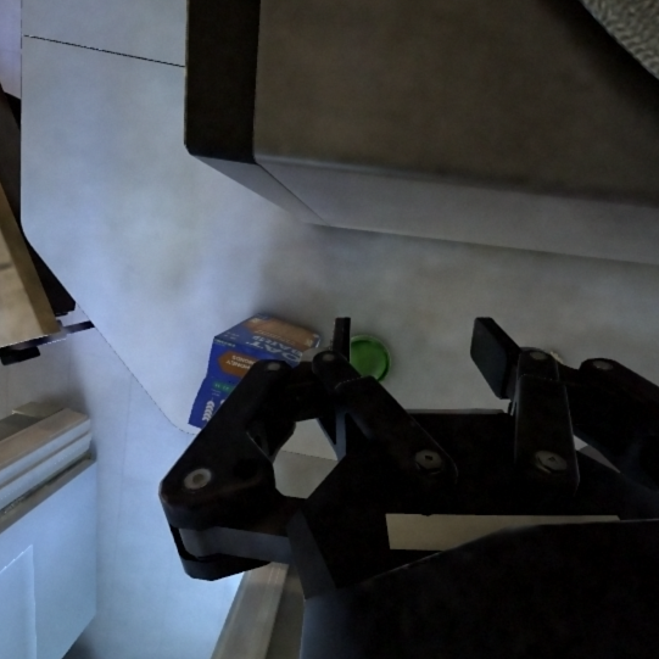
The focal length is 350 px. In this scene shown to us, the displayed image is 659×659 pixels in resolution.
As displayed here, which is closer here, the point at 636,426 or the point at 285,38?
the point at 636,426

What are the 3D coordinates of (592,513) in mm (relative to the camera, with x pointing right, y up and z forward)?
(51, -36, 66)

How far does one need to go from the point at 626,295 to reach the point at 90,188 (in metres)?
0.671

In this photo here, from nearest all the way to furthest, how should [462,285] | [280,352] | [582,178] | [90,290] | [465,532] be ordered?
[465,532], [582,178], [280,352], [462,285], [90,290]

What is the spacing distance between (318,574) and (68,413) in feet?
5.278

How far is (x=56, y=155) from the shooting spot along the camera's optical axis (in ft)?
1.449

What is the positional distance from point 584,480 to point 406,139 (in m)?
0.116

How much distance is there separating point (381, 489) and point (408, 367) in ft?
1.283

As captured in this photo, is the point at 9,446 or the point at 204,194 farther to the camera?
the point at 9,446

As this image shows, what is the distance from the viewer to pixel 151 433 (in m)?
1.345

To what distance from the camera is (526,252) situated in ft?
1.345

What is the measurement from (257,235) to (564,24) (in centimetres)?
36.7

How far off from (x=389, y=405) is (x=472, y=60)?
119 mm

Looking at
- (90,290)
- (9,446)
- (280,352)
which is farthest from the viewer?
(9,446)

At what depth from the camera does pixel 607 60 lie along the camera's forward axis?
0.112 metres

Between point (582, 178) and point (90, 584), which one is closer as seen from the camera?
point (582, 178)

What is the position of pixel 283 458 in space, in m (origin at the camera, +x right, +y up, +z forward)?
(-0.098, -0.282, 0.778)

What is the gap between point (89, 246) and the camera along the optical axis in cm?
46.2

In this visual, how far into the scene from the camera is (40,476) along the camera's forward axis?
1184mm

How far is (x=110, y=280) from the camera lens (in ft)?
1.536

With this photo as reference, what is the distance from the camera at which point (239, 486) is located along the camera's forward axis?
0.246 ft

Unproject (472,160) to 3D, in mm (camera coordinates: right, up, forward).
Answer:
(52, 61, 123)

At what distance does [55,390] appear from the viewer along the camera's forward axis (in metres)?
1.349
